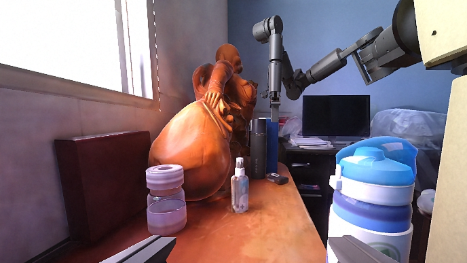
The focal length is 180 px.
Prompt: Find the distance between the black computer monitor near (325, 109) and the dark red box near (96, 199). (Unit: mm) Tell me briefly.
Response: roughly 1350 mm

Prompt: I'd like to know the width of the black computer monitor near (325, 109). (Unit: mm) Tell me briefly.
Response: About 486 mm, judging by the image.

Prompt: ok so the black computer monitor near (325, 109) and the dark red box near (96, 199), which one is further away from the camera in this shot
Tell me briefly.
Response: The black computer monitor is further.

